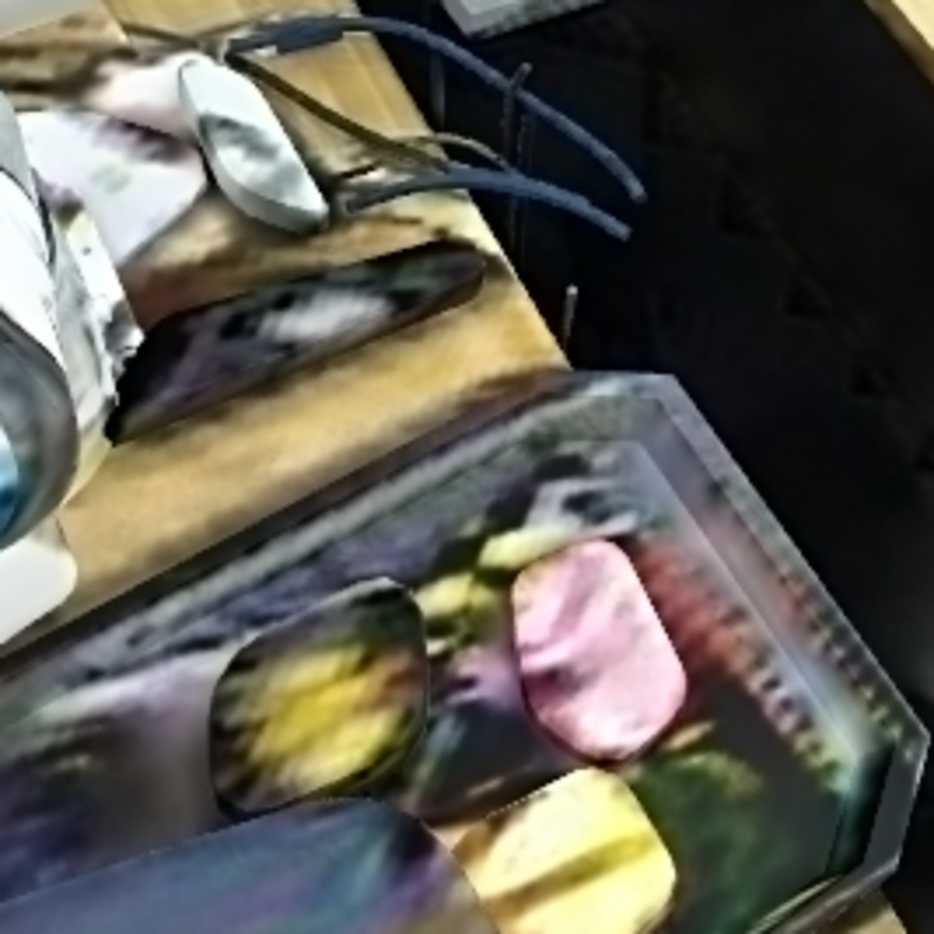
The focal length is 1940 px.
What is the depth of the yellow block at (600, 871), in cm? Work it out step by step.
Physical span ≈ 7.9 cm
Edges: (497, 924), (660, 842)
Span in the image = √((660 − 497)² + (924 − 842)²) = 182 px
Distance from the camera = focal length × physical span / span in the image = 1940 × 7.9 / 182 = 84.2 cm
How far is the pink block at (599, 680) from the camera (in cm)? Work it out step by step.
Physical span ≈ 10.8 cm
Edges: (539, 560), (639, 758)
Span in the image = √((639 − 539)² + (758 − 560)²) = 222 px
Distance from the camera = focal length × physical span / span in the image = 1940 × 10.8 / 222 = 94.4 cm
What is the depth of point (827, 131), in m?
2.14
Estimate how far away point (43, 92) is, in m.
1.14
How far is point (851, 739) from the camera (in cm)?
90.5
